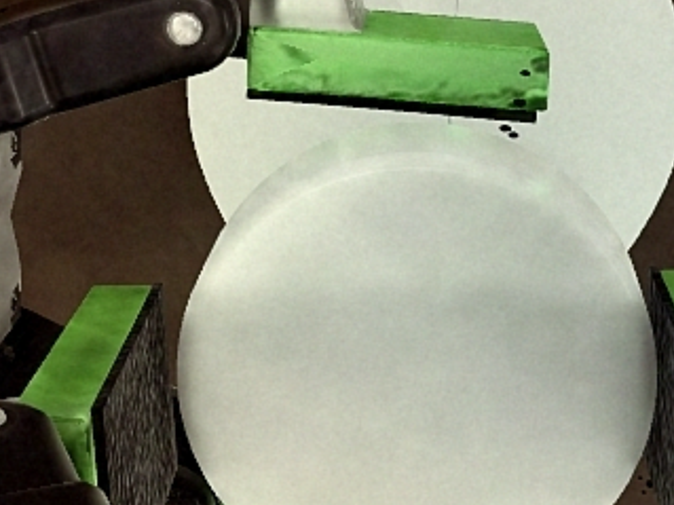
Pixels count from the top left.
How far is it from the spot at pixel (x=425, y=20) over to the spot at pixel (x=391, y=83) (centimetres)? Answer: 1.7 centimetres.
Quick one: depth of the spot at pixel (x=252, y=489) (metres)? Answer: 0.164 metres.
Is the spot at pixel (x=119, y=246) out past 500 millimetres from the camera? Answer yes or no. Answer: No.
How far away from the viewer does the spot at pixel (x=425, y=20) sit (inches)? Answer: 7.5 inches.
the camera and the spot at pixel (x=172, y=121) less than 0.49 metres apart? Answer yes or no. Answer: Yes.
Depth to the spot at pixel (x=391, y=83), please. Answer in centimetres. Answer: 17.8 centimetres.
